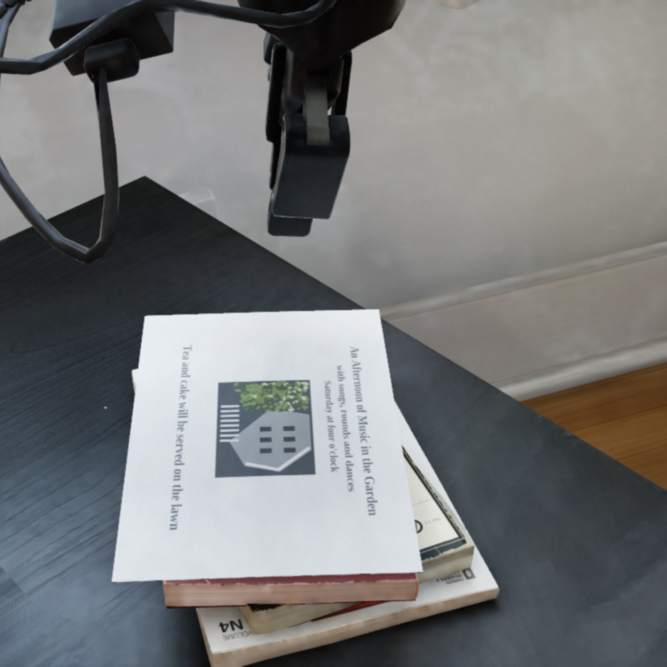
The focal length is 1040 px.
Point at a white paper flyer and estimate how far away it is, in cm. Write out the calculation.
Position in the image: (258, 473)
Edges: (128, 449), (400, 440)
Span in pixels = √((400 - 128)² + (449 - 440)²) = 272 px
Actual span ≈ 12.8 cm
Distance = focal length · actual span / span in pixels = 1040 · 12.8 / 272 = 48.9 cm
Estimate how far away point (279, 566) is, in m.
0.43
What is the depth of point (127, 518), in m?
0.46
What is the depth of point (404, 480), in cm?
47.0
